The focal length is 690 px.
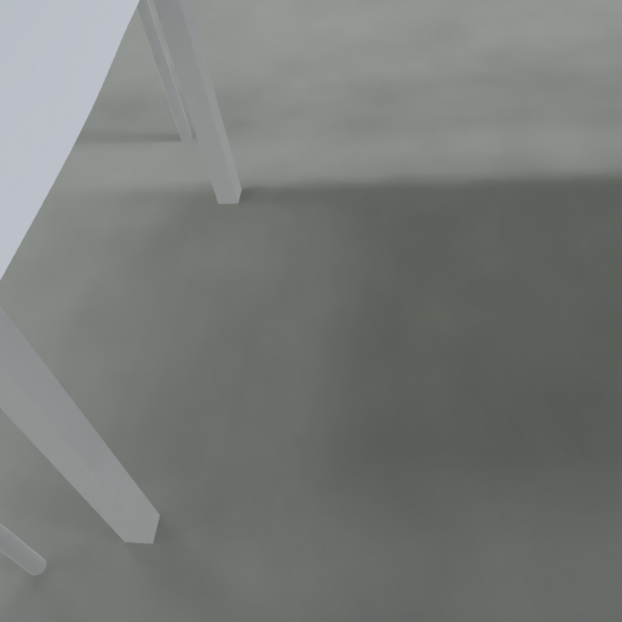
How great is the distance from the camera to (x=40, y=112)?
1.953ft

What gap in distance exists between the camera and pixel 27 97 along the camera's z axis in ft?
1.893

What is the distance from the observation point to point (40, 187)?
597 millimetres

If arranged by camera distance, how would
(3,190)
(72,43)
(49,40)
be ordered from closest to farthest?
(3,190)
(49,40)
(72,43)

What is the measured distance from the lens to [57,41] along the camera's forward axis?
0.623 meters

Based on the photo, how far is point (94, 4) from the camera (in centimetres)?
69.9

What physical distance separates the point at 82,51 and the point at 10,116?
0.148 m

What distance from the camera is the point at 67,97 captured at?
2.095 feet

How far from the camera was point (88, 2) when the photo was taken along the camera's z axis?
68.6 cm

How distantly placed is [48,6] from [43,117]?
0.326 ft

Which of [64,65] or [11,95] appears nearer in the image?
[11,95]

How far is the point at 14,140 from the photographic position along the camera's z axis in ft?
1.837

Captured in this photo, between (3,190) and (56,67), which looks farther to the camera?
(56,67)

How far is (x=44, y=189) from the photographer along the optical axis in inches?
23.75

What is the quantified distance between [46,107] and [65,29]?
8.8 cm

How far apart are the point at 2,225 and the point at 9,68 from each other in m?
0.126

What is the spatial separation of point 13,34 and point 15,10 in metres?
0.021

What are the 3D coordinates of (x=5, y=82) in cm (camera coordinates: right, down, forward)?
(-24.1, -18.1, 54.7)

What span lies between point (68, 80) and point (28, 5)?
0.076 meters

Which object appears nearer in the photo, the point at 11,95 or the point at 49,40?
the point at 11,95

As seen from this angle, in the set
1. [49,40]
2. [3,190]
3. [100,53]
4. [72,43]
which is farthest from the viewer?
[100,53]

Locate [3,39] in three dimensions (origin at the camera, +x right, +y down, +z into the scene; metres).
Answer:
(-0.241, -0.213, 0.544)

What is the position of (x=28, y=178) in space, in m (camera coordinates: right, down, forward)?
(-0.236, -0.111, 0.581)
